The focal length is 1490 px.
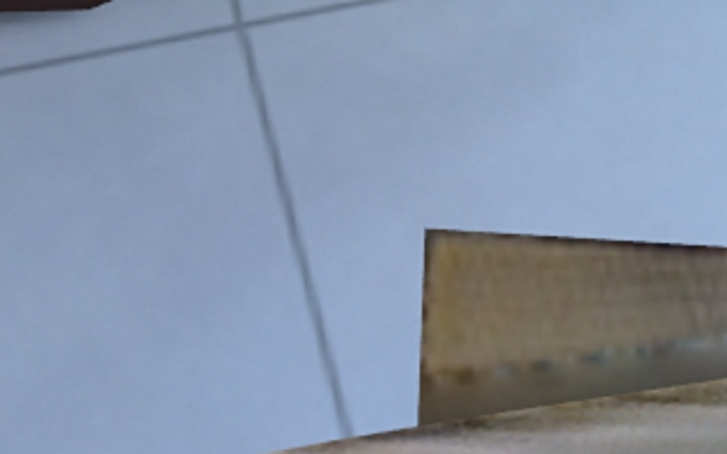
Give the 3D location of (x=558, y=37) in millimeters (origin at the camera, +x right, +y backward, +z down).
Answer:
(137, -1052, -133)

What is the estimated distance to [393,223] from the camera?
980mm

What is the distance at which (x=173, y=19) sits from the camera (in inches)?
41.65

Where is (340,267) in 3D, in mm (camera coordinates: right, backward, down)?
(-15, -964, 26)

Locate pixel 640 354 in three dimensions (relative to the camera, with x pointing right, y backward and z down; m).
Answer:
(0.028, -0.151, 0.013)

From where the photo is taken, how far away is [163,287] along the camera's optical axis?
956 millimetres

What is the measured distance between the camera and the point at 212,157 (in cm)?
100.4

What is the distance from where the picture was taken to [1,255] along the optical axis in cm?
96.7

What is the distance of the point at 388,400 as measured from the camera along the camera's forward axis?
919mm

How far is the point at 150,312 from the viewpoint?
948 mm

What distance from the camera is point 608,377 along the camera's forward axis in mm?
150

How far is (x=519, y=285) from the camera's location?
154mm
